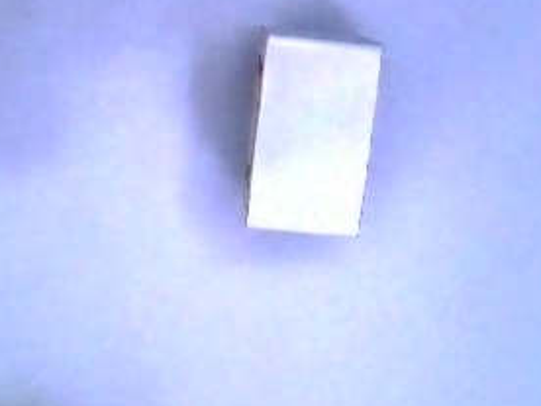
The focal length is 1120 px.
Could you estimate how far the white block at x=320, y=185 is from the camera, in inches?
8.0 inches
Could you estimate how far the surface at x=202, y=361 is from the camera, in inches?
9.9 inches
Could you estimate how far the surface at x=277, y=140 is from the camera, in inches?
7.9 inches
